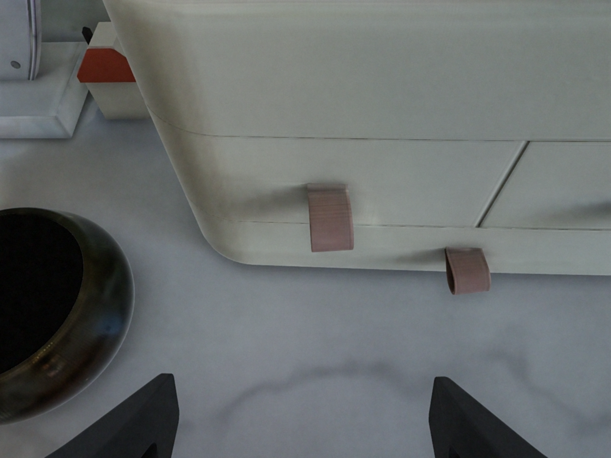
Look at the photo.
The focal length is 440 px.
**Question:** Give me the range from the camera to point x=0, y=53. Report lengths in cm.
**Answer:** That's 27.3 centimeters.

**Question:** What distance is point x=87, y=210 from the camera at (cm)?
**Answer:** 25.8 centimeters from the camera.

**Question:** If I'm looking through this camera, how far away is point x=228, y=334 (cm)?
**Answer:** 21.7 centimeters from the camera.

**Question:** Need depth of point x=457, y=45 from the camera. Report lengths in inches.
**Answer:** That's 4.3 inches.

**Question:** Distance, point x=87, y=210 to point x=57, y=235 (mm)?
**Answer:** approx 72 millimeters

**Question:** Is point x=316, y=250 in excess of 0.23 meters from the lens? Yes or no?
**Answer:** No.

